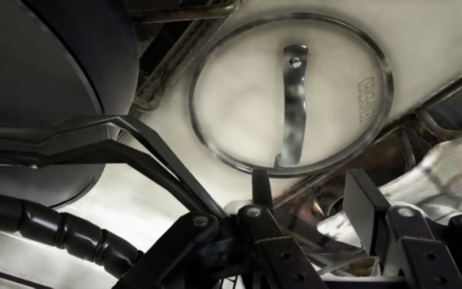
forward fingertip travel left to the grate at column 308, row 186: 0.173 m
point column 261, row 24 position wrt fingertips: left: 0.017 m, up: 0.072 m and forward: 0.098 m
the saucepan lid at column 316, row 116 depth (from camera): 0.283 m
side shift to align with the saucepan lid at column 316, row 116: right: 0.031 m
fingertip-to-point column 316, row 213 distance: 0.188 m
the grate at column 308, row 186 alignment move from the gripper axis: right: 0.040 m and down: 0.085 m
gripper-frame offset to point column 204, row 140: left: 0.062 m, down: 0.027 m and forward: 0.146 m
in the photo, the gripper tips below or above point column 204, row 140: below
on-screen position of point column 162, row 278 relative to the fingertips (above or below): below
